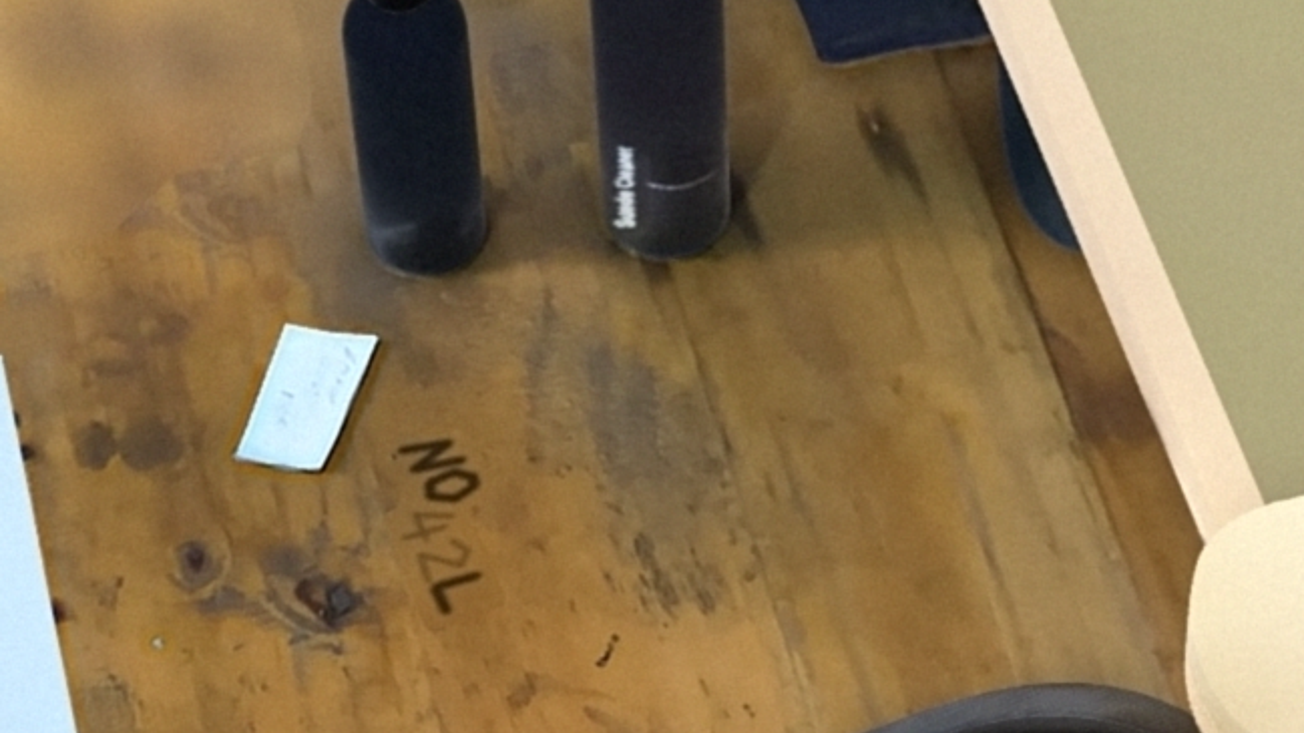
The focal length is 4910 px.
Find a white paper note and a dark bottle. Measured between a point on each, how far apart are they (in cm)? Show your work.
White paper note: pixel (334, 370), depth ~ 149.2 cm
Dark bottle: pixel (645, 87), depth ~ 145.6 cm
Gap in the image plane ~ 12.9 cm
Depth gap = 149.2 - 145.6 = 3.6 cm
Straight-line distance = sqrt(gap in the image plane**2 + depth gap**2) = sqrt(12.9**2 + 3.6**2) = 13.4 cm
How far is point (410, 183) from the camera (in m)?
1.481
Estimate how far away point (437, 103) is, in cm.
145.6
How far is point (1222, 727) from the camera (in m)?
1.081
